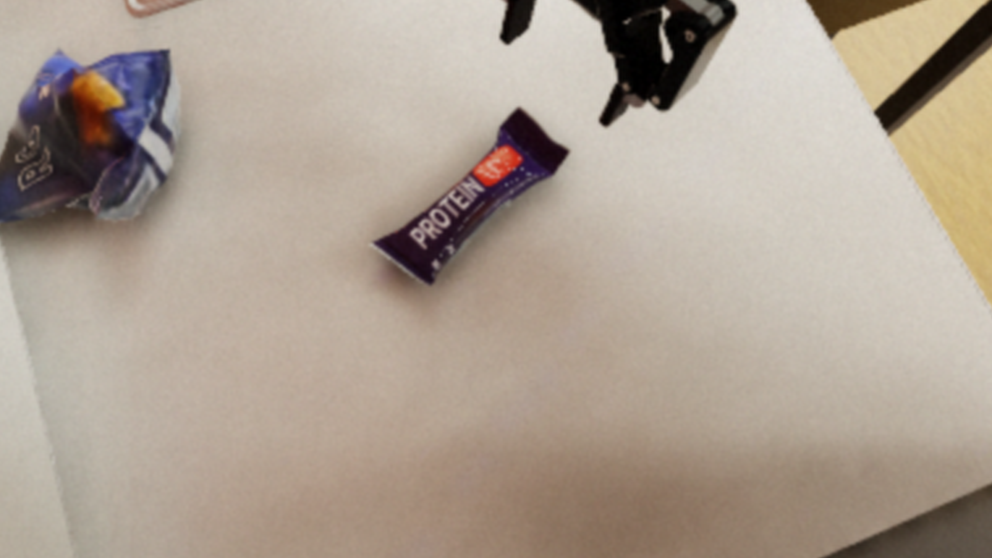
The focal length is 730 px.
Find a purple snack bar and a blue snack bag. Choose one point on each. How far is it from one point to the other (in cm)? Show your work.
Purple snack bar: at (451, 213), depth ≈ 47.2 cm
Blue snack bag: at (116, 124), depth ≈ 44.6 cm
Difference across the image ≈ 21.1 cm
Depth difference = 47.2 − 44.6 = 2.6 cm
Distance = √(difference across the image² + depth difference²) = √(21.1² + 2.6²) = 21.3 cm
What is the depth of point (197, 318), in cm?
48.1
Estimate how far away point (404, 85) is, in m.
0.527
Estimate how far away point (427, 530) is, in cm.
44.5
